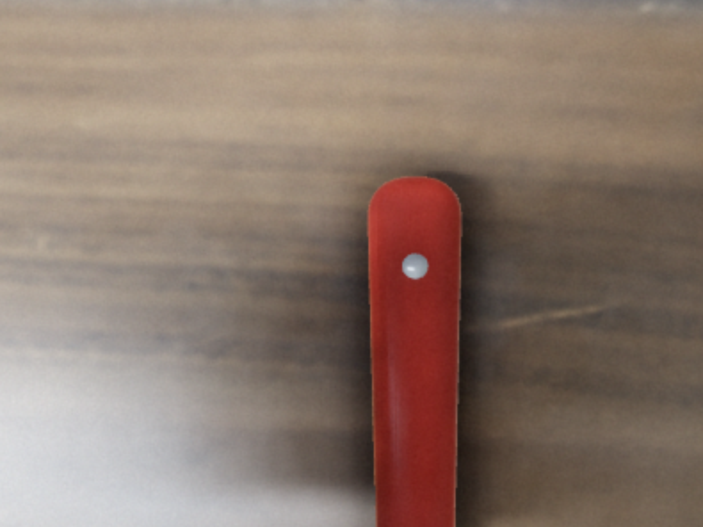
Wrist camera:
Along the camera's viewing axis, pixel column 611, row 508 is 12.9 centimeters out.
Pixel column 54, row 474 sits 13.5 centimeters from the camera.
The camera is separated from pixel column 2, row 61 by 13.8 centimeters.
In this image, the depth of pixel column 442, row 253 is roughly 12.0 centimeters.
